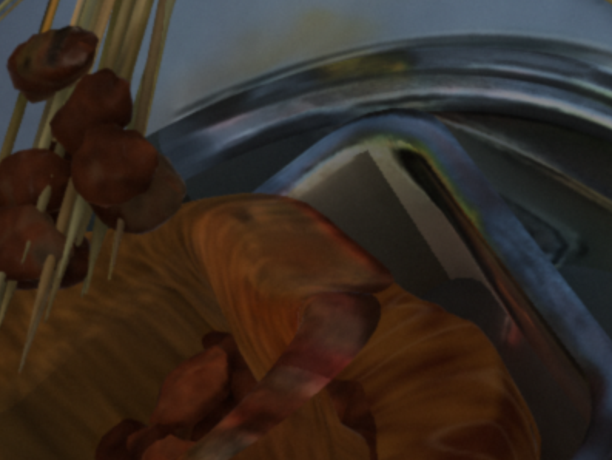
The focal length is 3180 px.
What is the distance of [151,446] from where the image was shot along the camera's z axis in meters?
1.003

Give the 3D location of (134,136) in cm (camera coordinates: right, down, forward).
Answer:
(-4.4, -2.4, 82.1)

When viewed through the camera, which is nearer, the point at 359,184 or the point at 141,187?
the point at 141,187

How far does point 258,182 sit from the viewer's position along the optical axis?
3.485ft

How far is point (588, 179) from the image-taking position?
3.293ft

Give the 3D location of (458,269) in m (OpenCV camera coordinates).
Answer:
(0.050, 0.013, 1.051)

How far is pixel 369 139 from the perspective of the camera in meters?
1.022

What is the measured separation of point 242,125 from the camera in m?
1.053

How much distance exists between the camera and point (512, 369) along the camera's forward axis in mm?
1026

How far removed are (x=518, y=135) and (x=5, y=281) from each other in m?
0.226

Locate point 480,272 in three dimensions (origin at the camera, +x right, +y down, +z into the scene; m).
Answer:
(0.057, 0.014, 1.038)

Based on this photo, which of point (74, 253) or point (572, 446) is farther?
point (572, 446)

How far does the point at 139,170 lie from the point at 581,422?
229 millimetres

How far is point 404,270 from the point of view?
41.41 inches

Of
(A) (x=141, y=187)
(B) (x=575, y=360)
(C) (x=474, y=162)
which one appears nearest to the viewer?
(A) (x=141, y=187)

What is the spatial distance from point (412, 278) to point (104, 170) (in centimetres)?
25.3

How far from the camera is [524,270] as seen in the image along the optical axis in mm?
950

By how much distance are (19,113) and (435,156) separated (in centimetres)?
18.3

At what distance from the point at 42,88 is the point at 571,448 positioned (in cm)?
23.5

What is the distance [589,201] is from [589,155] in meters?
0.032

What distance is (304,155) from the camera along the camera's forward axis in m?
1.032

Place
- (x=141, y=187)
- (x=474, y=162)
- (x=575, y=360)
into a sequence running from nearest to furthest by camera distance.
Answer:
(x=141, y=187) < (x=575, y=360) < (x=474, y=162)

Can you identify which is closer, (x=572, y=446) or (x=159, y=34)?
(x=159, y=34)
